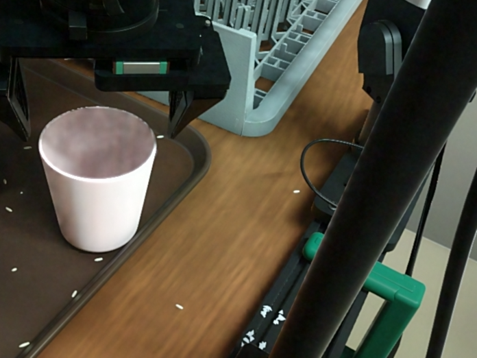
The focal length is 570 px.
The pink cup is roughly 7.0 cm across.
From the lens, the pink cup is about 42.4 cm away.
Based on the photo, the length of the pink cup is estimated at 10.1 cm.
